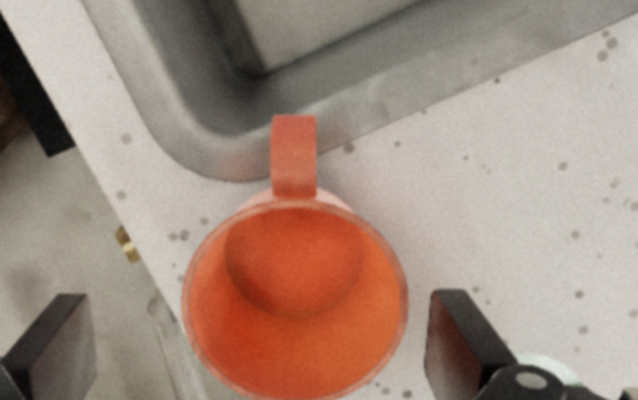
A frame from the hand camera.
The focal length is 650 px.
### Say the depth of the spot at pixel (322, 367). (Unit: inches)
I'd say 7.1 inches.

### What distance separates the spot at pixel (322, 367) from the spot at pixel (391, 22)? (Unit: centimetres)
The distance is about 12.9 centimetres.

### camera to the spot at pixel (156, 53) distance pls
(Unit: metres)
Its depth is about 0.182 metres.

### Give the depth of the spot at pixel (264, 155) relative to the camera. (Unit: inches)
Depth: 7.6 inches.

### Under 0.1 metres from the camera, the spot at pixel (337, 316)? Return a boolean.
false

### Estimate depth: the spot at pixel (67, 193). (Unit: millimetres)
Estimated at 766 millimetres.

